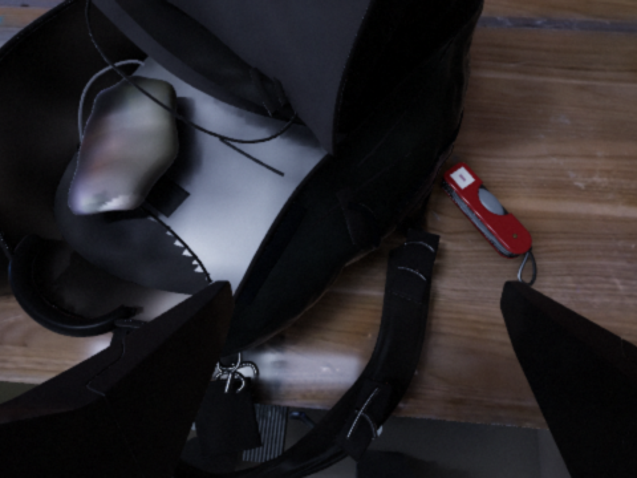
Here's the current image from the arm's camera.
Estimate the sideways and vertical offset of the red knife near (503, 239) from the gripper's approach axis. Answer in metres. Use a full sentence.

The sideways and vertical offset from the gripper's axis to the red knife near (503, 239) is 0.143 m to the right and 0.094 m down.

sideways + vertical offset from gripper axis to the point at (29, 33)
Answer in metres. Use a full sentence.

The in-plane displacement from the gripper axis to the point at (29, 33) amounts to 0.304 m to the left and 0.085 m up.

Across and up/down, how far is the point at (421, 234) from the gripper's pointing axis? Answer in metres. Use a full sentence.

The sideways and vertical offset from the gripper's axis to the point at (421, 234) is 0.058 m to the right and 0.081 m down.

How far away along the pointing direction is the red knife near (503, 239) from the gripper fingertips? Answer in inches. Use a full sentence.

Only counting the approach direction, the red knife near (503, 239) is forward of the fingertip plane by 8.5 in.

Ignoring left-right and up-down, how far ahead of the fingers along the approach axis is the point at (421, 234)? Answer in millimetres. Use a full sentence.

The fingertips would draw even with the point at (421, 234) after a forward move of 203 mm.

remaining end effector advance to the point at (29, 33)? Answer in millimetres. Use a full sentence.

The point at (29, 33) lies ahead of the gripper tips, along the gripper axis, by 283 mm.

